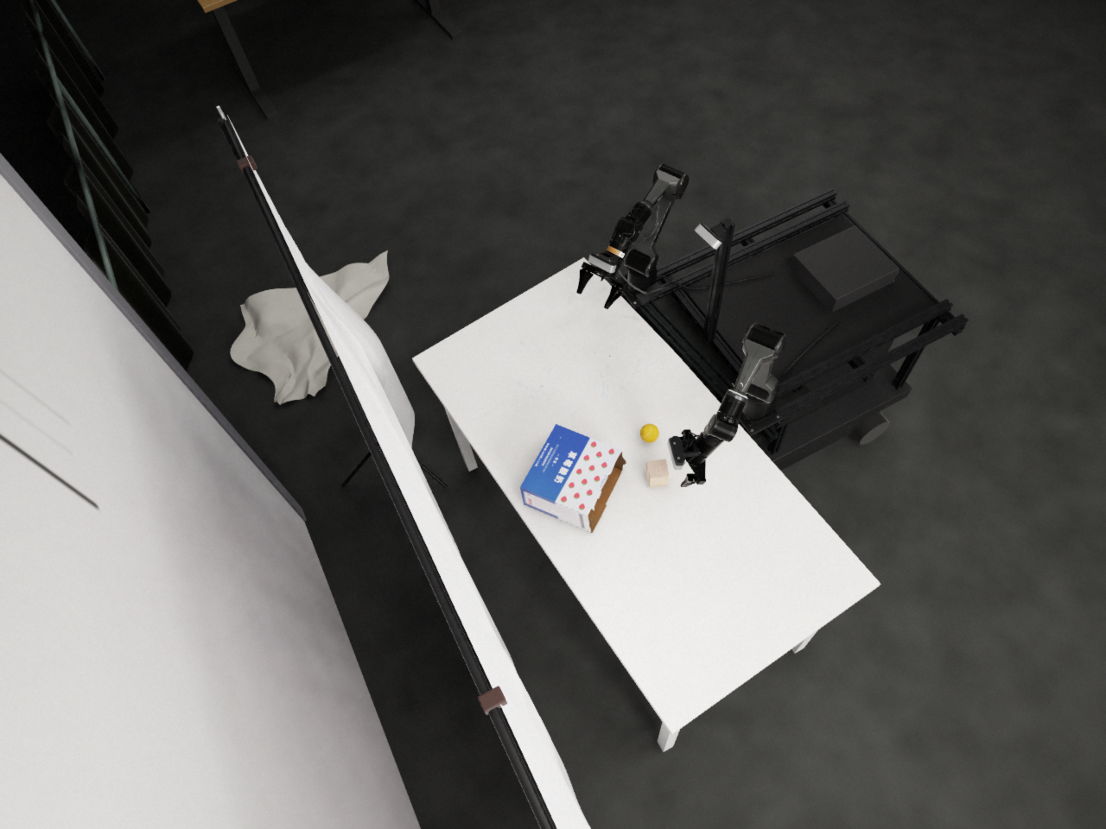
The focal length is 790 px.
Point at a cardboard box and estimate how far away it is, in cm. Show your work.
Position in the image: (565, 466)
Opposite edges: (554, 517), (589, 437)
Apparent size = √((589 − 554)² + (517 − 437)²) = 87 px
Physical size ≈ 25.2 cm
Distance from the camera = focal length × physical size / apparent size = 790 × 25.2 / 87 = 228.8 cm
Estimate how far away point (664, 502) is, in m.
2.298
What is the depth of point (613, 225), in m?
3.880
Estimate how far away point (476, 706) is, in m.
2.765
